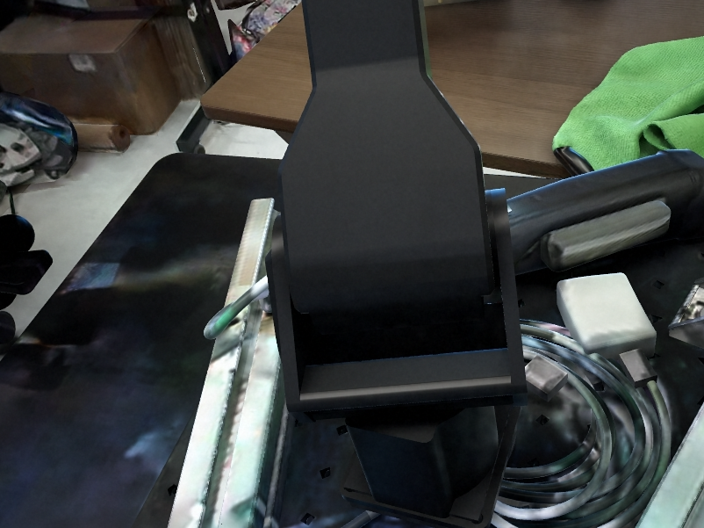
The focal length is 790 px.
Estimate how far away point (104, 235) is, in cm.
58.6
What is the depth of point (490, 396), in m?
0.266
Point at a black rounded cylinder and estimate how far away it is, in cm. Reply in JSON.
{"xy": [673, 201], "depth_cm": 44.4}
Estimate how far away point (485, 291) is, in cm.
26.0
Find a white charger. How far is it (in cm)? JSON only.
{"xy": [602, 327], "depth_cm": 40.9}
